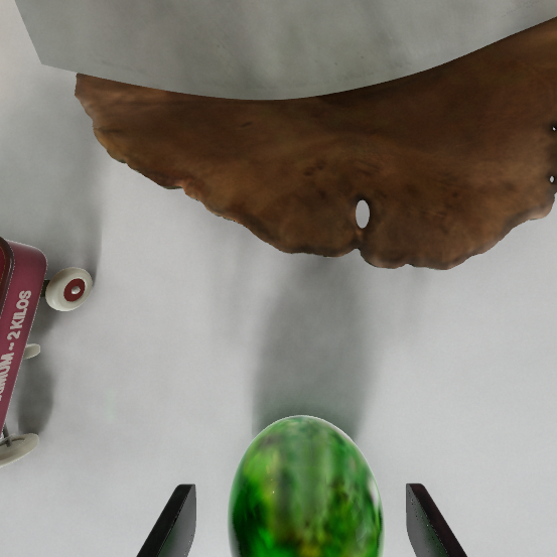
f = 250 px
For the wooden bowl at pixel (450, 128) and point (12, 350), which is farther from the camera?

point (12, 350)

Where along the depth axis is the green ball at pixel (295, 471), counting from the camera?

97 mm

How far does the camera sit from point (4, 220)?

148 mm

